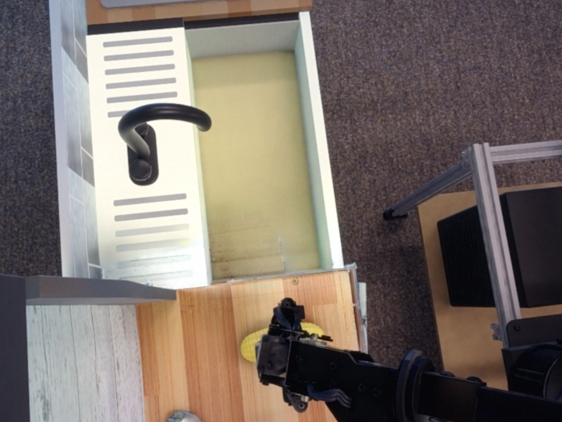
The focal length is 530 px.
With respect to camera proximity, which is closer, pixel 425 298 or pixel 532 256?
pixel 532 256

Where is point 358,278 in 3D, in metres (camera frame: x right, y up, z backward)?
(0.165, -0.145, -1.139)

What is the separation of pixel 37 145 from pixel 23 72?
0.567 ft

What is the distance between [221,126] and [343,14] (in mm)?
657

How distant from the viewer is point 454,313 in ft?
3.180

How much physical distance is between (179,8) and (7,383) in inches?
21.32

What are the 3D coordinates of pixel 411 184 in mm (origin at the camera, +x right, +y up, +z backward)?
(287, 59, -1183)

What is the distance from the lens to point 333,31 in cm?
123.3

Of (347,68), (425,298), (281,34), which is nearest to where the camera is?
(281,34)

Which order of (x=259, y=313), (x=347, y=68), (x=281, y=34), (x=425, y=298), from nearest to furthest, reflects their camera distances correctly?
(x=259, y=313) < (x=281, y=34) < (x=425, y=298) < (x=347, y=68)

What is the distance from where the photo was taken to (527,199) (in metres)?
0.733

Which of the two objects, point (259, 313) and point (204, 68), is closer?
point (259, 313)

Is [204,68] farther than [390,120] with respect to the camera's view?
No

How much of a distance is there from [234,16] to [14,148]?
0.708m

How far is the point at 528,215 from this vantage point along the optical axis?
72.9cm

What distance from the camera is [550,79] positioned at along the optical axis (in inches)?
49.19

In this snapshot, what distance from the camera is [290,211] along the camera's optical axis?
72.4 cm

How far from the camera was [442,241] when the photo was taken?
0.970 meters

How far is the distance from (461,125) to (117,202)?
87.0 centimetres

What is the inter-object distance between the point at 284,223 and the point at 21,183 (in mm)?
695

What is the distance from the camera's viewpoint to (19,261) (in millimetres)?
1096

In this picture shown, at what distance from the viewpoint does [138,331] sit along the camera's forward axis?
1.920 ft

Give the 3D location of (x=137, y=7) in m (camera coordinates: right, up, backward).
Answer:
(-0.177, 0.251, -0.651)
